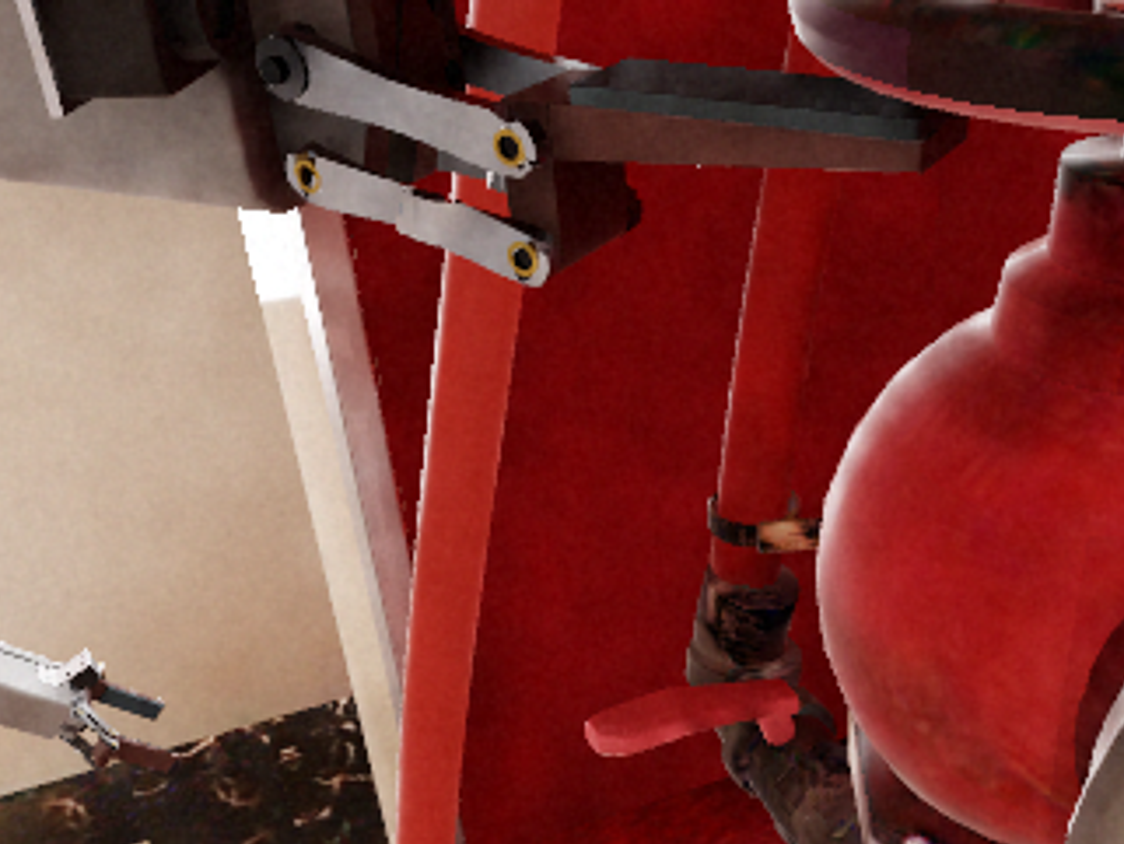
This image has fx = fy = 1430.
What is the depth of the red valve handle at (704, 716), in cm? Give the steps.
Real size ≈ 6.6 cm
Opposite edges: (584, 725), (797, 710)
Size in the image = sqrt((797 - 584)^2 + (725 - 710)^2) = 214 px
Depth = focal length * real size / size in the image = 1430 * 6.6 / 214 = 44.1 cm
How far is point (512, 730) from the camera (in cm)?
54.4
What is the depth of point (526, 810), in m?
0.568
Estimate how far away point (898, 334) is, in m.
0.530
